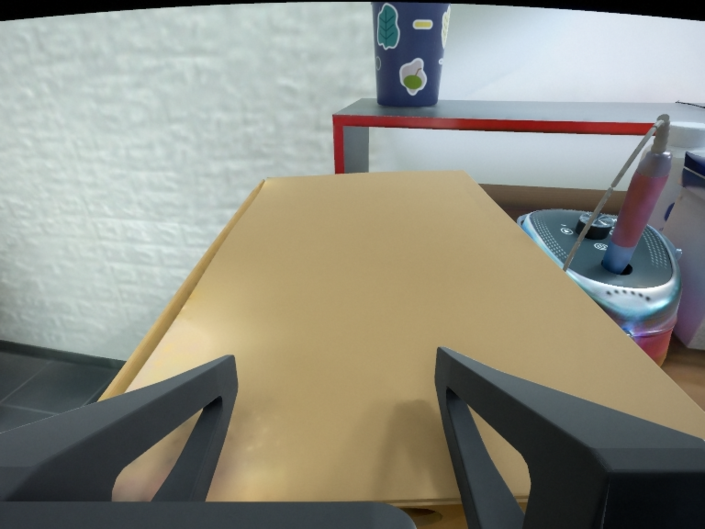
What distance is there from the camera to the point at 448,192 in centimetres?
32.4

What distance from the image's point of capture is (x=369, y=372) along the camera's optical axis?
0.142 meters

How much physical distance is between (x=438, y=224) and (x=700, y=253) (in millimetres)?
256

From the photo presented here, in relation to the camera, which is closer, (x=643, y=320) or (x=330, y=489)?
(x=330, y=489)

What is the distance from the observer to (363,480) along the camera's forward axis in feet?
0.342

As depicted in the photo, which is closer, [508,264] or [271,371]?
[271,371]

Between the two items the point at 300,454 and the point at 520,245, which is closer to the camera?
the point at 300,454

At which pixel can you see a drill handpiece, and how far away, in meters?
(635, 208), 0.254 meters

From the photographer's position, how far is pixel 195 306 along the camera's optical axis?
0.612 ft

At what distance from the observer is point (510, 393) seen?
0.072 m

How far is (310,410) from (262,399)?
0.064 feet

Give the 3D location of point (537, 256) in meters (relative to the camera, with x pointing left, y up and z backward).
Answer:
(-0.110, 0.005, -0.216)

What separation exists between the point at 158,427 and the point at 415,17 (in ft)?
1.989

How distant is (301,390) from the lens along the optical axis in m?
0.136

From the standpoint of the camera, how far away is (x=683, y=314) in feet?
1.105

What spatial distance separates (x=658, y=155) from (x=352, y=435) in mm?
257

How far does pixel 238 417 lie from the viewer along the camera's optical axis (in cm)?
12.7

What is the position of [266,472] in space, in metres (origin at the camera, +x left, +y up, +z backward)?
(0.026, -0.062, -0.108)
